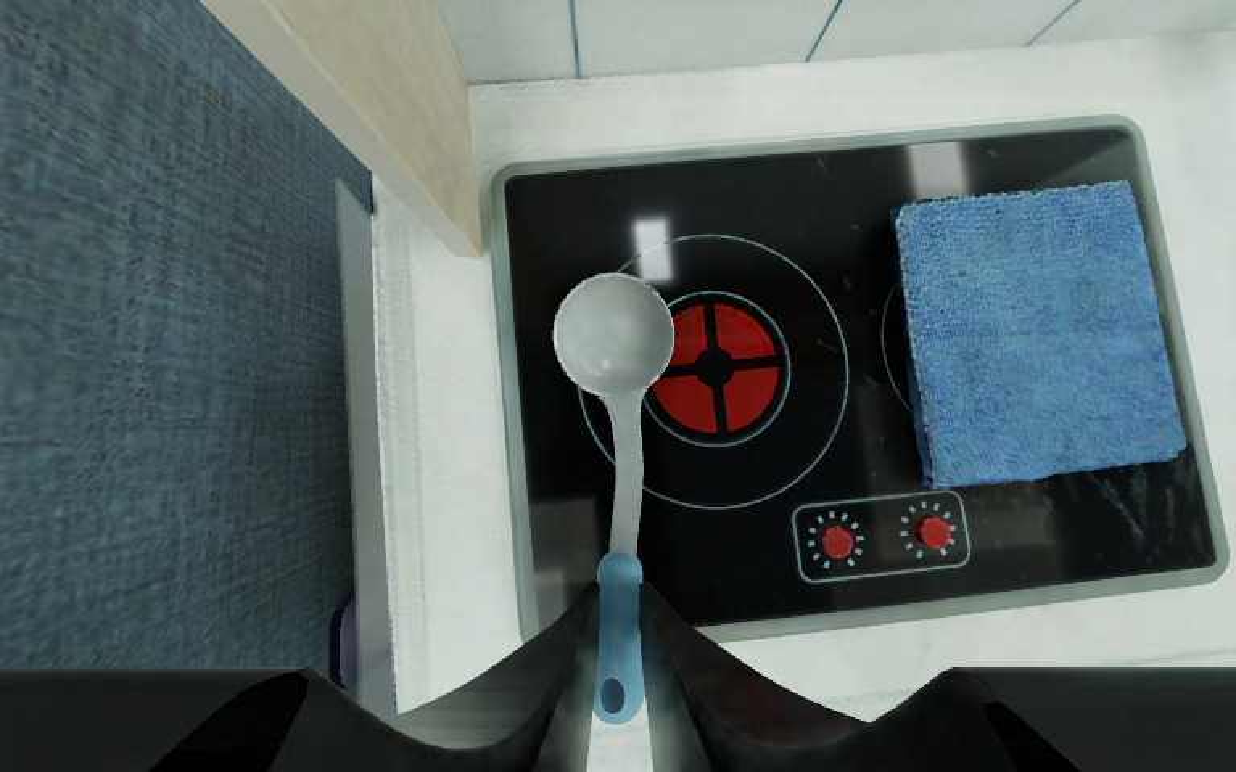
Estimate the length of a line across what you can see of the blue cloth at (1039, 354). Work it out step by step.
True size: about 10.9 cm
Edge pixels: (1020, 191), (1053, 474)
Size in the image = sqrt((1053 - 1020)^2 + (474 - 191)^2) = 285 px
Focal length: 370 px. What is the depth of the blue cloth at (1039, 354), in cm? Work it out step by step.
Distance from the camera = focal length * true size / size in the image = 370 * 10.9 / 285 = 14.2 cm
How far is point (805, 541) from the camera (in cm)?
14.2
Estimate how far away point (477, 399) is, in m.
0.147
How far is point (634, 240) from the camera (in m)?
0.148
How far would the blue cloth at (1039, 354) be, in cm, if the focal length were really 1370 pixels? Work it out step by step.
Distance from the camera = focal length * true size / size in the image = 1370 * 10.9 / 285 = 52.4 cm
